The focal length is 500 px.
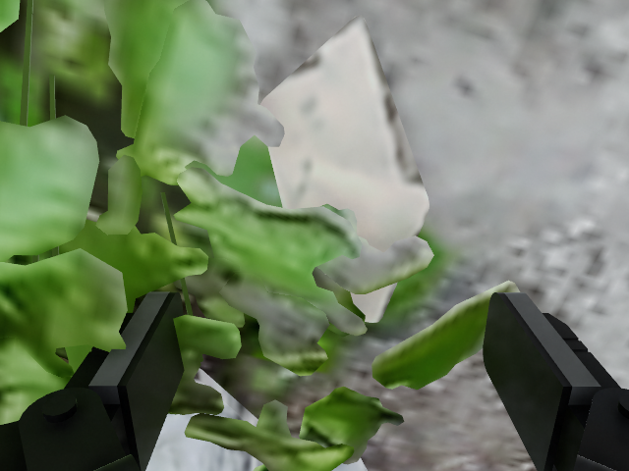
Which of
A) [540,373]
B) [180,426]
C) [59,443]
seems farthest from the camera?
[180,426]

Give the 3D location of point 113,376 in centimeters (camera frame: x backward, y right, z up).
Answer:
(-9.0, -3.6, -2.5)

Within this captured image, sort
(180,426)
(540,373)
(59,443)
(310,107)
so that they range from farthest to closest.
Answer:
(180,426) > (310,107) > (540,373) > (59,443)

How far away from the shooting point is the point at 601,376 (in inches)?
3.79

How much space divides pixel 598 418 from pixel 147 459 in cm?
8.2

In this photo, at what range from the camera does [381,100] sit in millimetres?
159

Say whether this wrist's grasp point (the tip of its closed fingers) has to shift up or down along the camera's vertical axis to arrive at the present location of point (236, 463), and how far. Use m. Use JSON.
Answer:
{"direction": "down", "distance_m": 0.070}

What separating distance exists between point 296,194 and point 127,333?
0.268 feet

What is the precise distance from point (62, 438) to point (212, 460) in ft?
0.456

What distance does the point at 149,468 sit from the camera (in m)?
0.204

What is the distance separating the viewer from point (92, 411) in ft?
0.264

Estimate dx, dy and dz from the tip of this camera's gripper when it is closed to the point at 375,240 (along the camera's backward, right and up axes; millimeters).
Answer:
(-47, 16, 19)

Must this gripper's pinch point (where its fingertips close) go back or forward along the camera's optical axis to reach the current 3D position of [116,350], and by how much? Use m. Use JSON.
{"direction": "back", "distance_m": 0.031}

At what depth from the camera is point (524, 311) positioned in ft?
0.363

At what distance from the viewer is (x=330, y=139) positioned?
162mm

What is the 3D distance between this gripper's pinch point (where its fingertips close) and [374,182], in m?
0.057

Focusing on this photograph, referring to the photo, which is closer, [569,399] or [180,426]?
[569,399]

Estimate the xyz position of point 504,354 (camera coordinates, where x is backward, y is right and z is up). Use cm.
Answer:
(-11.4, 4.3, -2.7)

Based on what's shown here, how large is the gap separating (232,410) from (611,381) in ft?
0.466

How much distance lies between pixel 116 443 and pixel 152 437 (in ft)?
0.098

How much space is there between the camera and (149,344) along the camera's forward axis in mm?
100

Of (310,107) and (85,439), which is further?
(310,107)

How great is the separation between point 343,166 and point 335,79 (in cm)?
2.7

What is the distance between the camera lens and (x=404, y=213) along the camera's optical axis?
6.79 inches

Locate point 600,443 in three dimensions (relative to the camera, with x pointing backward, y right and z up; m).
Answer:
(-0.074, 0.042, -0.031)

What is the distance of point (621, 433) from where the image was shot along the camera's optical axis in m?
0.076
